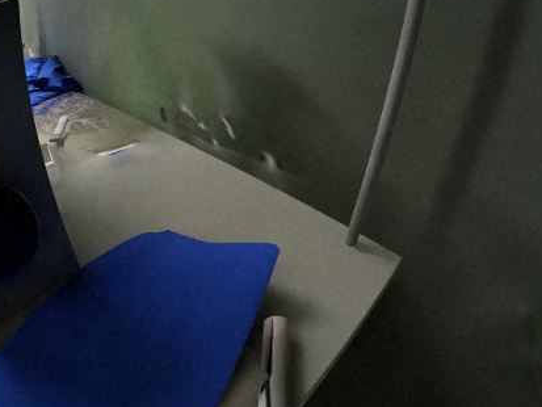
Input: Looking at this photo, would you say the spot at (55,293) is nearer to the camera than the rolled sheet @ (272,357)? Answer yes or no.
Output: No.
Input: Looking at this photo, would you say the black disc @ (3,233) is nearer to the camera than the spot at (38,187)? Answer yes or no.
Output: Yes.
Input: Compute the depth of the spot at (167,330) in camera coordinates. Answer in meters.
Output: The spot at (167,330) sits about 0.229 meters away.
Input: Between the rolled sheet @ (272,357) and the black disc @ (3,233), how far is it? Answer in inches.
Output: Somewhere around 8.2 inches.
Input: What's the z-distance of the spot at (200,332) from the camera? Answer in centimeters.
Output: About 22.6 centimeters from the camera.
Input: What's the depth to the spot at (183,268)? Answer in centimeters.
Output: Roughly 27.6 centimeters.
